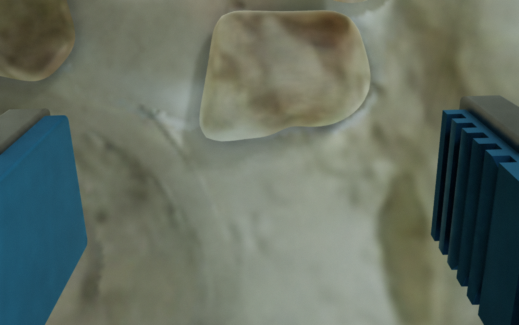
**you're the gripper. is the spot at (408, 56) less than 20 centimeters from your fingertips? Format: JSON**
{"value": true}

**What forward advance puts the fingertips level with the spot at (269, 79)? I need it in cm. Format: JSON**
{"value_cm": 8.2}

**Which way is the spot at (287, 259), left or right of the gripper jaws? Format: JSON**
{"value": "right"}

